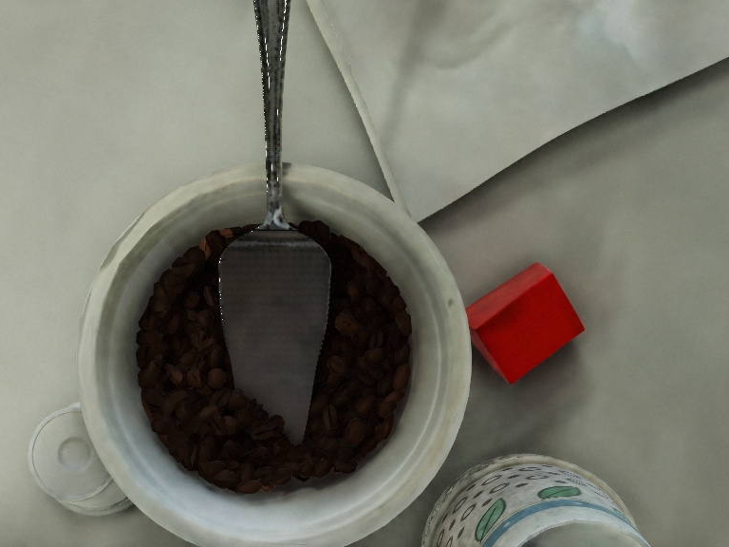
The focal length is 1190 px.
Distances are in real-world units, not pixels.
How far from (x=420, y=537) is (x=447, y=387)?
85 millimetres

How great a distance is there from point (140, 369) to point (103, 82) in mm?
138

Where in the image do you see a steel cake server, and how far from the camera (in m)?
[286,270], 0.492 m

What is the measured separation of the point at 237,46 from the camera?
54.2cm

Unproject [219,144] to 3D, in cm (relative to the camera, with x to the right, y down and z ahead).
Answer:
(-6.5, -5.8, 53.6)

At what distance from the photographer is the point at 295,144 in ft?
1.758

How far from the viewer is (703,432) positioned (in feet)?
1.705

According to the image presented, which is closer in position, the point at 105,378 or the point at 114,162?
the point at 105,378

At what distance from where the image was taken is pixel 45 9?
0.544 m

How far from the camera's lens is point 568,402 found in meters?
0.521

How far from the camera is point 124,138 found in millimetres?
537

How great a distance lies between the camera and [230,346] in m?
0.497

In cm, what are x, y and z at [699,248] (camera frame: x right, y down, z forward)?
(14.8, -1.1, 52.9)

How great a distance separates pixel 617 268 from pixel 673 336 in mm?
39

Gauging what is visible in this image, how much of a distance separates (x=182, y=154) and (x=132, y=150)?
2.3cm

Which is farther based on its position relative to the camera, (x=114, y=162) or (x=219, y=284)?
(x=114, y=162)

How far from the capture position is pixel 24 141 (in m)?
0.537
